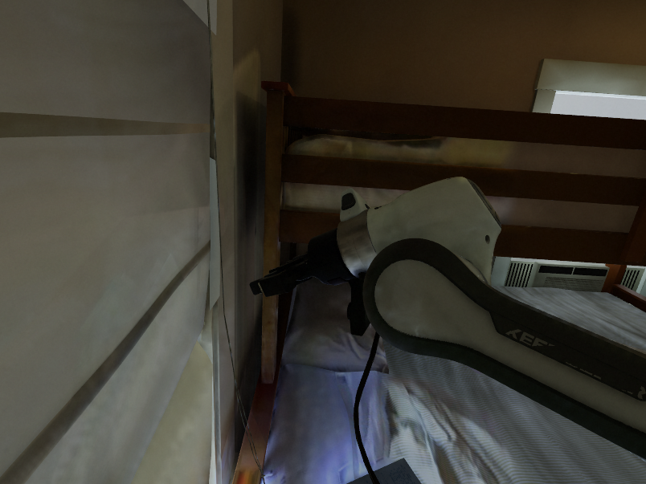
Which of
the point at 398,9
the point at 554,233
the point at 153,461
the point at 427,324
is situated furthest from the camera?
the point at 398,9

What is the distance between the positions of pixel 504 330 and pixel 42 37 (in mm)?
368

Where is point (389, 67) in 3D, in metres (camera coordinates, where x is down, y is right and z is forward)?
(-0.952, 0.355, 1.695)

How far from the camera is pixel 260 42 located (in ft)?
3.394

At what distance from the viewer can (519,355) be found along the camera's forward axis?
23.7cm

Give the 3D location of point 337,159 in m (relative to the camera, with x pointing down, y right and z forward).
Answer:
(-0.224, 0.037, 0.841)

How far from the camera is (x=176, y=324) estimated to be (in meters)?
0.499

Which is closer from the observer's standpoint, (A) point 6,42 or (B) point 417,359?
(A) point 6,42

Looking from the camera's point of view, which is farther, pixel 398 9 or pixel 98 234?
pixel 398 9

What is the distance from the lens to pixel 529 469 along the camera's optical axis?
0.929 metres

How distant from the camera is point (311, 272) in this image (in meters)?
0.442

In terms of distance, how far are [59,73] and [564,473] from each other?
135.8 centimetres

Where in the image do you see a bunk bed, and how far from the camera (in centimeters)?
[399,120], 81.1 centimeters

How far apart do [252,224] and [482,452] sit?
1003mm

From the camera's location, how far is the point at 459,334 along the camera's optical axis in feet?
0.829

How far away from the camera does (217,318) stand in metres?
0.702

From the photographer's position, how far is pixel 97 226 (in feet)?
0.878

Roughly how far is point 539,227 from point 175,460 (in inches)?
40.10
